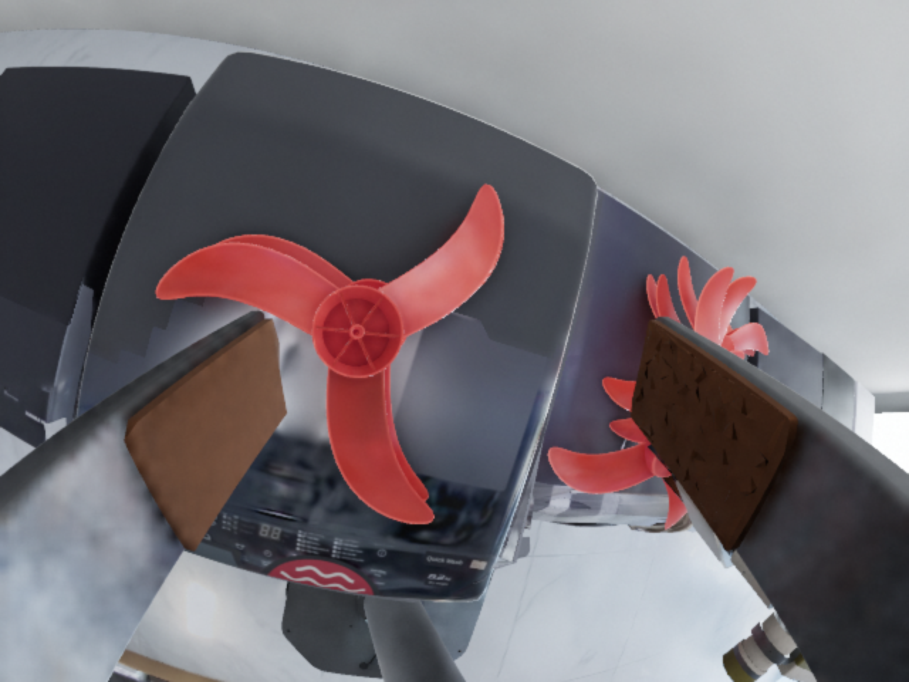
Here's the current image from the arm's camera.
- lateral gap from the fingertips to the point at (182, 182): Left by 291 millimetres
- Tool tip up/down in camera frame to the point at (291, 105): Up
- Euclidean distance to the point at (193, 306) from fingertips: 365 millimetres
- the point at (291, 105) offset left or right of the gripper: Left by 183 millimetres
